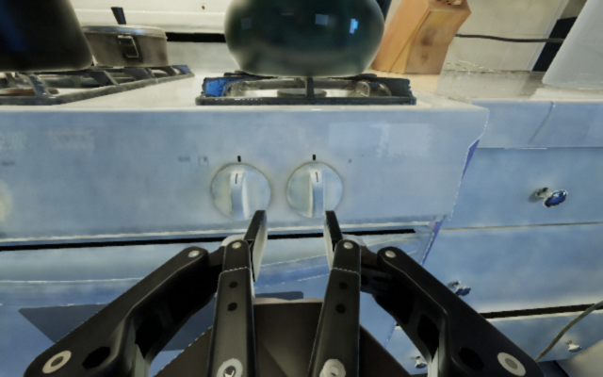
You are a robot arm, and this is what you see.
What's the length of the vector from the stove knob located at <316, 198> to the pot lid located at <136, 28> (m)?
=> About 0.53 m.
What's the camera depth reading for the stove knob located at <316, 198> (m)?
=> About 0.20 m.
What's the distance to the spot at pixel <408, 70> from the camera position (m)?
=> About 0.57 m.
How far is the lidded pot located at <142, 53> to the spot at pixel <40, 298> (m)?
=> About 0.47 m.
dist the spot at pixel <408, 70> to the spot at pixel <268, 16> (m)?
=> About 0.51 m.
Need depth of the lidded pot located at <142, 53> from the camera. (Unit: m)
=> About 0.45 m.
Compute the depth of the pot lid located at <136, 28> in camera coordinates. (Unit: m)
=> About 0.43 m.
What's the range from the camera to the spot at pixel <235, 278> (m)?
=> About 0.08 m.
